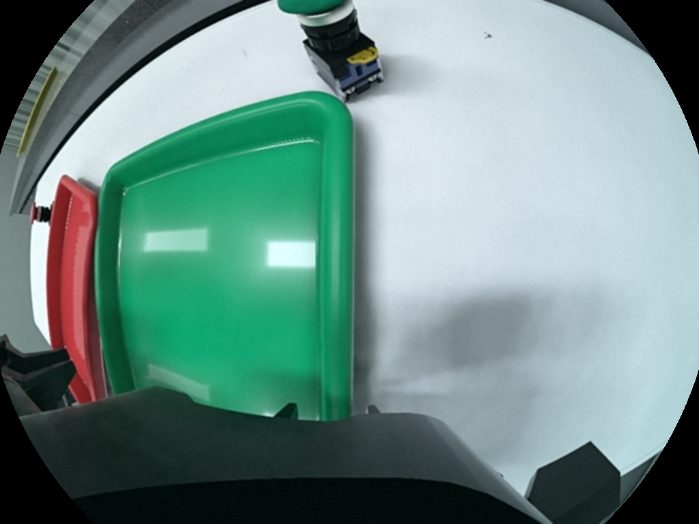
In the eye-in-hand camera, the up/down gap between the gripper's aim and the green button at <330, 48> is 18.7 cm up.
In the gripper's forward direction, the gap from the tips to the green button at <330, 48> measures 0.5 cm.
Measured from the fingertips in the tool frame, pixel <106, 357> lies 23.2 cm to the left, 2.1 cm down and 3.4 cm forward.
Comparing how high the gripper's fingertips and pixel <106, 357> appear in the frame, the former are lower.
